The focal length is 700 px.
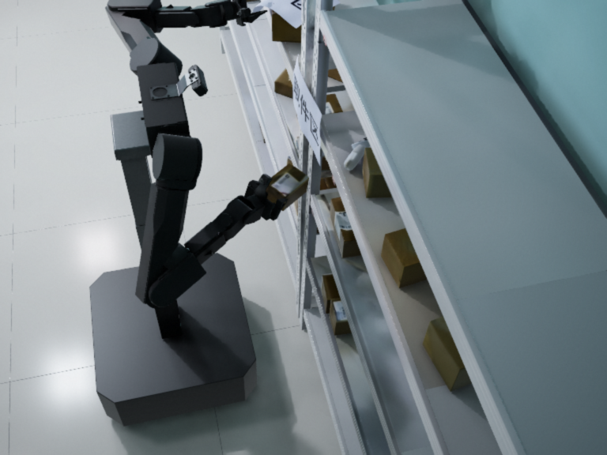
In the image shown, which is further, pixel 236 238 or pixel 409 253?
pixel 236 238

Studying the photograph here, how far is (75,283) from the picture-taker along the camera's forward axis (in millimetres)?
3188

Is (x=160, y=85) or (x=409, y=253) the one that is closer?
(x=409, y=253)

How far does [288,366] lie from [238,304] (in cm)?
35.7

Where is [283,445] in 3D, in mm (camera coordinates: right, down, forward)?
(-79, 856, 2739)

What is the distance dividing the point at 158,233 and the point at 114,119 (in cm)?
40.3

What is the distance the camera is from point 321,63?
196.0 cm

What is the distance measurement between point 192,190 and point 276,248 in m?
0.568

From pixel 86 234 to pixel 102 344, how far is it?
32.46 inches

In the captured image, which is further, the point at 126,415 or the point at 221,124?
the point at 221,124

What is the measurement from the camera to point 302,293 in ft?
9.501

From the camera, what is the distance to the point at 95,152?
3.718m

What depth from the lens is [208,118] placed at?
154.12 inches

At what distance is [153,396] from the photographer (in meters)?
2.600

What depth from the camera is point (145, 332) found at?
9.037 feet

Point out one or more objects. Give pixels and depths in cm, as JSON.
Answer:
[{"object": "white paper sign", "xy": [306, 119], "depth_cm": 215.4}]

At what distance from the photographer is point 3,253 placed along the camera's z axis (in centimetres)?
328.2

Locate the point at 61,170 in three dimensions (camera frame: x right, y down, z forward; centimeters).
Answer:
(-126.3, -29.9, 363.0)
